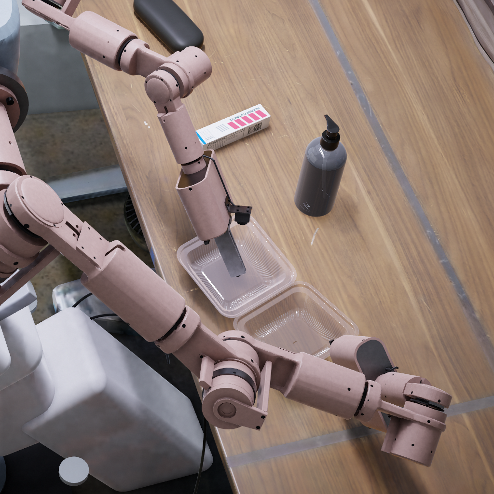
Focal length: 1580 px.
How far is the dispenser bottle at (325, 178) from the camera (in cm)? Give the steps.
Real size ≈ 6.9 cm
Opposite edges: (300, 172), (340, 182)
Apparent size = sqrt((340 - 300)^2 + (182 - 172)^2) = 41 px
Distance = focal length * real size / apparent size = 1580 * 6.9 / 41 = 265.9 cm
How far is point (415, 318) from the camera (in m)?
2.598
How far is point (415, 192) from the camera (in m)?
2.762
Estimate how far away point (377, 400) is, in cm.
212.6
